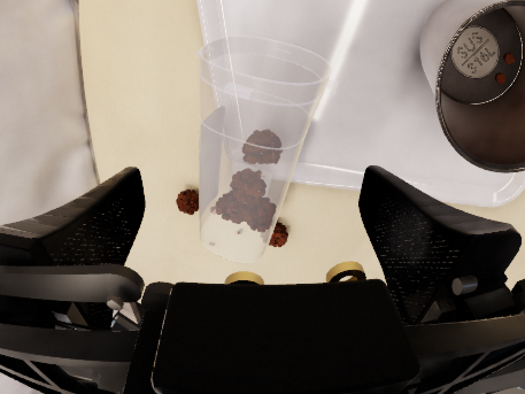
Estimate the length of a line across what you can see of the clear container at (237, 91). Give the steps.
Real size ~ 15.5 cm
Opposite edges: (266, 38), (270, 238)
Size in pixels = sqrt((270 - 266)**2 + (238 - 38)**2) = 200 px
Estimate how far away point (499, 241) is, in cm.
5.7
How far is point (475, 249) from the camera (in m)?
0.06
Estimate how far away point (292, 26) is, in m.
0.19
